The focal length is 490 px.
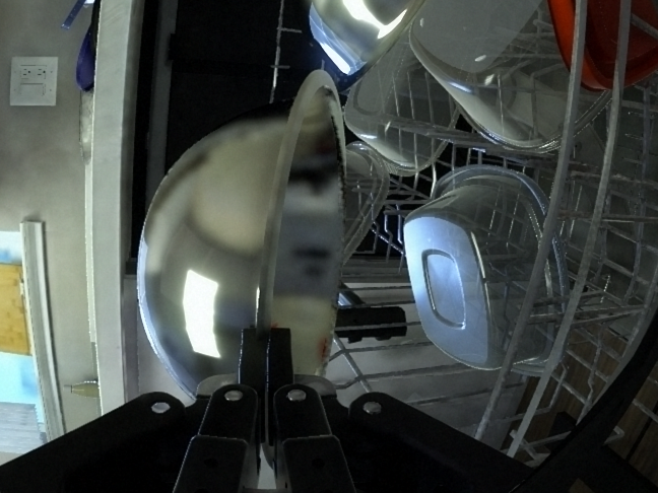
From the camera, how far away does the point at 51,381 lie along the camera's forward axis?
1267 mm

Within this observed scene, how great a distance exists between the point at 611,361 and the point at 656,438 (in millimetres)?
185

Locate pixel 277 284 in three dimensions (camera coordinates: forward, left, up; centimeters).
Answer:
(33.1, 3.5, -2.6)

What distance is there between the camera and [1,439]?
122.0 centimetres

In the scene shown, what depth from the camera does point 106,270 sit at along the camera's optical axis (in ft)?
1.91

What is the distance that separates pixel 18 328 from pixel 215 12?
1.04m

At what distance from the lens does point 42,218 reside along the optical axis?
3.677 feet

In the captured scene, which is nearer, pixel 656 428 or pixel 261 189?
pixel 261 189

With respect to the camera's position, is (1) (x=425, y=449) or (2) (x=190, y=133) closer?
(1) (x=425, y=449)

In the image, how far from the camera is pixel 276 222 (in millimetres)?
154

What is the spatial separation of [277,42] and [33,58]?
0.76 m

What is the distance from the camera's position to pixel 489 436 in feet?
3.20

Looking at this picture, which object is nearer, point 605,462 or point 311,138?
point 311,138

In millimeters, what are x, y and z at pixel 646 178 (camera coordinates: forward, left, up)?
(269, -206, 42)

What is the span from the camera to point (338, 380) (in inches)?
31.23

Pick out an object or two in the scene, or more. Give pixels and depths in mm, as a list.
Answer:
- silver bowl [208,224]: 171 mm

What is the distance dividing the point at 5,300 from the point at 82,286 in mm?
252

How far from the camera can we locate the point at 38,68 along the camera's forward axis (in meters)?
0.99
